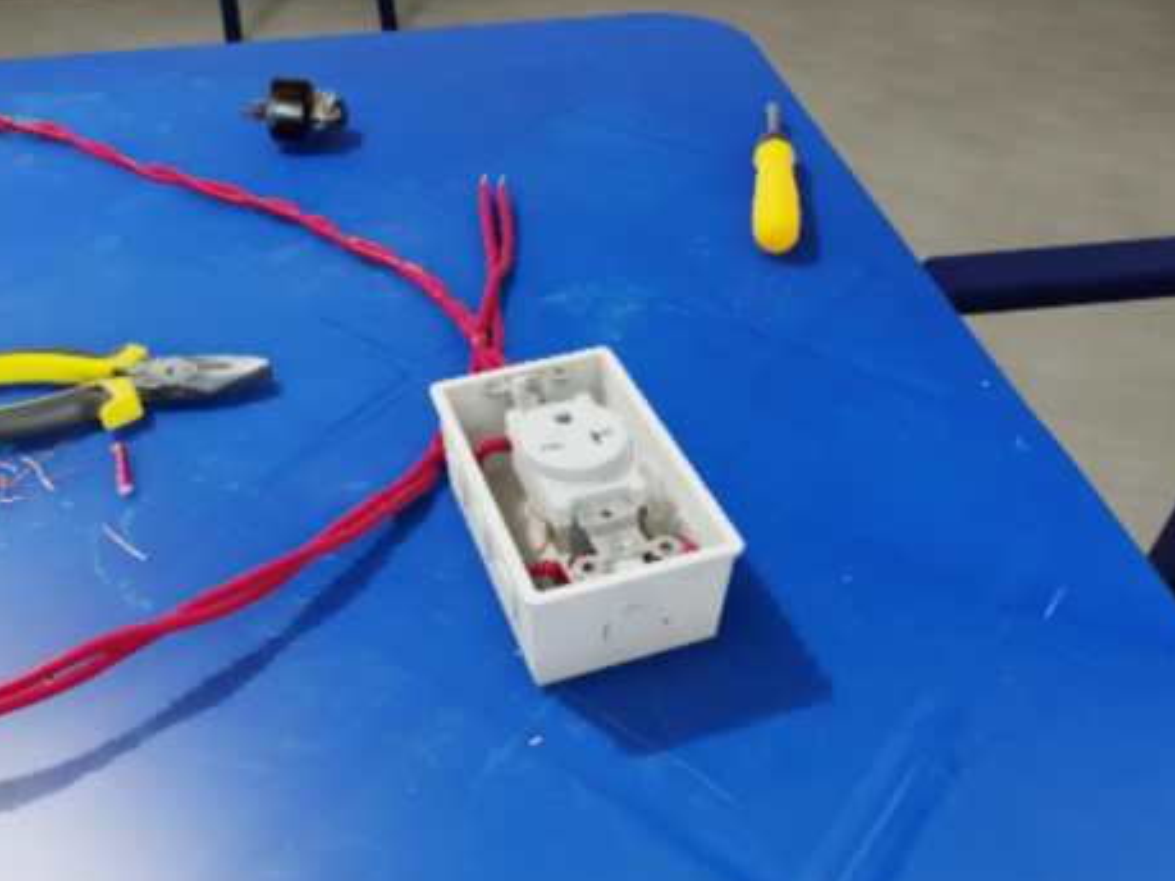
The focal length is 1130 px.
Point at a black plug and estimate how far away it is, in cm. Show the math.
Position in the image: (300, 108)
Endpoints: (243, 110), (344, 110)
Span in pixels = 344 - 243 = 101 px
True span: about 5.9 cm
Depth = focal length * true span / span in pixels = 1130 * 5.9 / 101 = 66.0 cm
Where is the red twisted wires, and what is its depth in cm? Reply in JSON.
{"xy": [341, 533], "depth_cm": 39.0}
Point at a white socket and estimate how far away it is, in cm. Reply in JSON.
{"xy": [592, 462], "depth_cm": 35.3}
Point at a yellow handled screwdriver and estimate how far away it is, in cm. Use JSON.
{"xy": [779, 198], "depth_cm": 54.9}
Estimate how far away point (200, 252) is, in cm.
57.6
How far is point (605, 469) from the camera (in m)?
0.35
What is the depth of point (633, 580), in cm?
32.9
